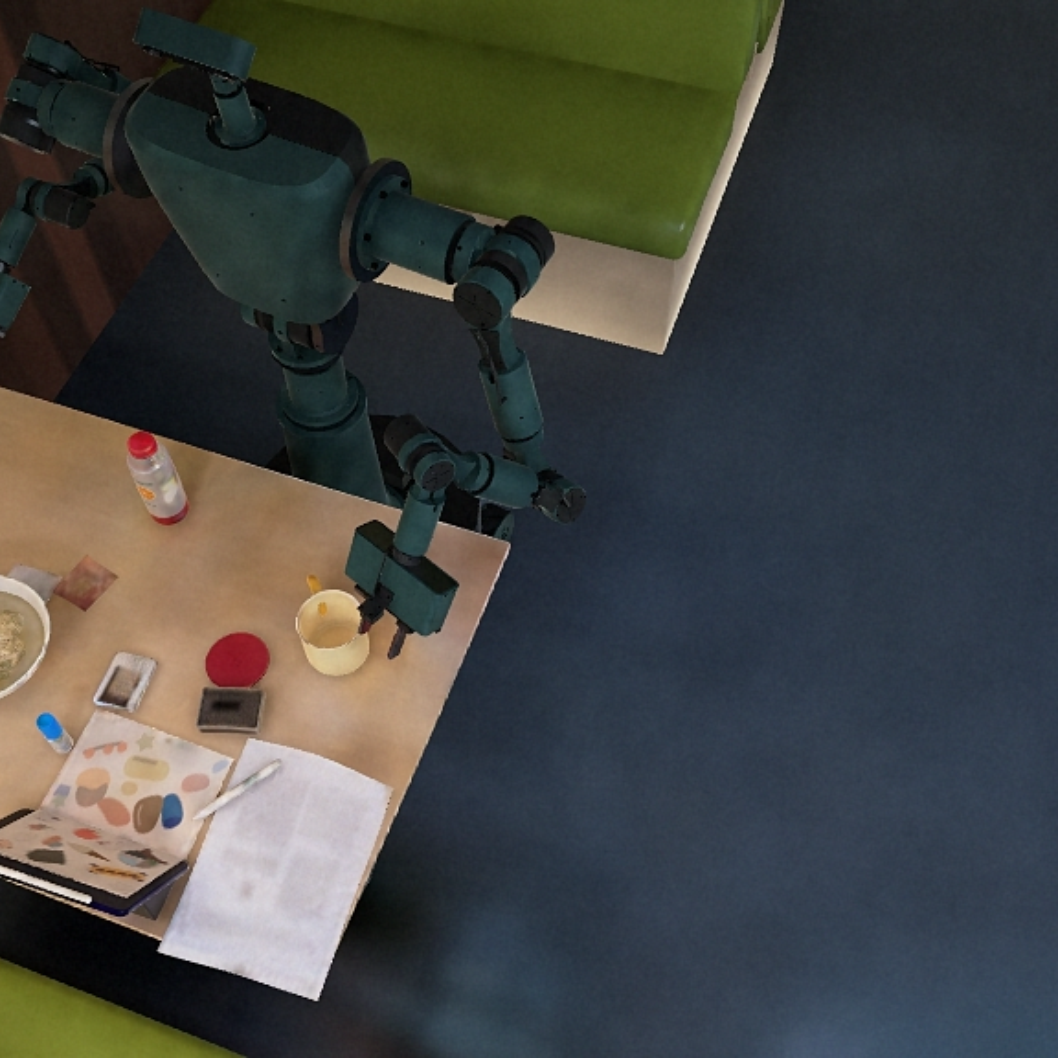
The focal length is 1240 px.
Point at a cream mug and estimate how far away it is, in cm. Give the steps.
Location: (335, 636)
Edge pixels: (317, 577), (343, 673)
Apparent span = sqrt((343 - 317)**2 + (673 - 577)**2) = 99 px
Physical span ~ 14.5 cm
Distance from the camera = focal length * physical span / apparent span = 1240 * 14.5 / 99 = 181.6 cm
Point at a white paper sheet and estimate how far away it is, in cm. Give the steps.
Location: (265, 882)
Edge pixels: (238, 975), (317, 755)
Apparent span = sqrt((317 - 238)**2 + (975 - 755)**2) = 234 px
Physical span ~ 30.3 cm
Distance from the camera = focal length * physical span / apparent span = 1240 * 30.3 / 234 = 160.6 cm
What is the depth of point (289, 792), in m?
1.694
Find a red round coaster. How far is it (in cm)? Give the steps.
Location: (252, 656)
Edge pixels: (206, 659), (269, 659)
Apparent span = 269 - 206 = 63 px
Physical span ~ 9.3 cm
Distance from the camera = focal length * physical span / apparent span = 1240 * 9.3 / 63 = 183.0 cm
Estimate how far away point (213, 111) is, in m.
1.639
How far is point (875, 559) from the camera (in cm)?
274.0
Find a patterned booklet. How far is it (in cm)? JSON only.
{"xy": [122, 810], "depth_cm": 168.4}
